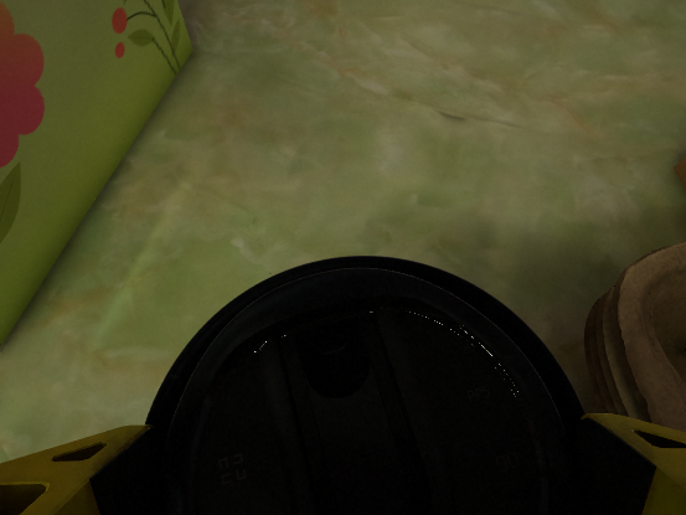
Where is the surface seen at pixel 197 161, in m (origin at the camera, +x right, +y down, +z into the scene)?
(-0.081, -0.053, 0.296)

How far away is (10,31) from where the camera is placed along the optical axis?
0.675ft

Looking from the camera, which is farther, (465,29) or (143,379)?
(465,29)

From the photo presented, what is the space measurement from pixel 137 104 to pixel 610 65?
0.933ft

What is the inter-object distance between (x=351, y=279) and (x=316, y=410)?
2.4 cm

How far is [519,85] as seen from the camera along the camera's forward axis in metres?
0.32

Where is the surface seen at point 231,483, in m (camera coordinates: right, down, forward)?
(-0.019, 0.038, 0.089)

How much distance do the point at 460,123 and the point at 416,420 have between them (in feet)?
0.81

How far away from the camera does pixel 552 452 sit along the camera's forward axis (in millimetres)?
88

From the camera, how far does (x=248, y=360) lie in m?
0.10

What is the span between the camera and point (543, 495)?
0.281 ft

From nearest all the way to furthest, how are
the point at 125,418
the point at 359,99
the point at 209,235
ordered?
the point at 125,418 < the point at 209,235 < the point at 359,99

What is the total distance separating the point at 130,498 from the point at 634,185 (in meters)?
0.29

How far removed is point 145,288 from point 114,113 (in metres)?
0.10

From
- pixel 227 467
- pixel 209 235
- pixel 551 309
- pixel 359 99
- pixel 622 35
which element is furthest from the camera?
pixel 622 35

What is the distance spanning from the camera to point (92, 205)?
0.28 metres

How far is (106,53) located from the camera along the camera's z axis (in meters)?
0.26

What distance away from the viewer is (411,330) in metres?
0.10

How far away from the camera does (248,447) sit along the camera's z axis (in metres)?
0.09

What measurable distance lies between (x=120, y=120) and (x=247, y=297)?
0.22 m

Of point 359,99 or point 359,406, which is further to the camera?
point 359,99

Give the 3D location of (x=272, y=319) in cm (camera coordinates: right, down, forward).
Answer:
(-1.3, 1.1, 9.5)

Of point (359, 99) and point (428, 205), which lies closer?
point (428, 205)
